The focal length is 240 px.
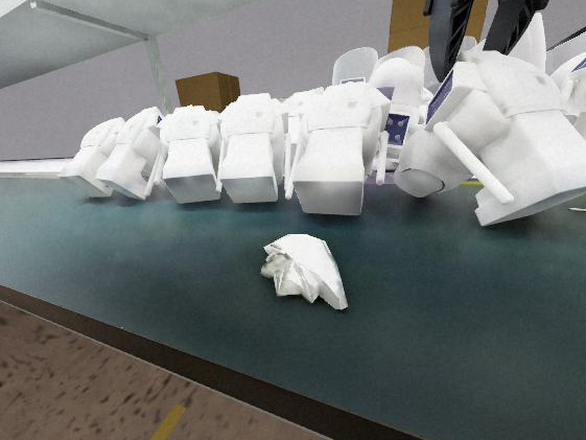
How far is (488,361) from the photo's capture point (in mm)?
116

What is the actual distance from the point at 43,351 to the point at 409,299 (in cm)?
159.8

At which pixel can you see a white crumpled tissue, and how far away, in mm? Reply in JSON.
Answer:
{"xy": [290, 261], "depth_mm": 185}

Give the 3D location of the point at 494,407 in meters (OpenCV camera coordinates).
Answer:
(0.082, 0.078, 0.096)

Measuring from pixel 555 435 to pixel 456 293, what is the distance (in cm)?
8.5

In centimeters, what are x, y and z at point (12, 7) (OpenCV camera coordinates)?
(-92.5, -68.1, 79.6)

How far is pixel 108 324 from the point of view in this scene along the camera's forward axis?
143 mm

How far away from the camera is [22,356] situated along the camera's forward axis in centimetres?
93.4

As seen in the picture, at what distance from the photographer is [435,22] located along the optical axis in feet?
0.90

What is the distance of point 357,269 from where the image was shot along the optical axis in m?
0.20

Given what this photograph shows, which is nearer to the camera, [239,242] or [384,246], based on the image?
[384,246]

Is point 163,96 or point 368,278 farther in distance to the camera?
point 163,96

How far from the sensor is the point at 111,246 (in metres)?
0.26

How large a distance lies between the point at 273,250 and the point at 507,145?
0.23 m

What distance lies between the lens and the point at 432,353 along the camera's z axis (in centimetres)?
12.0

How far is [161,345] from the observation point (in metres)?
0.13

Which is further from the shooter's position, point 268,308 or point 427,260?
point 427,260
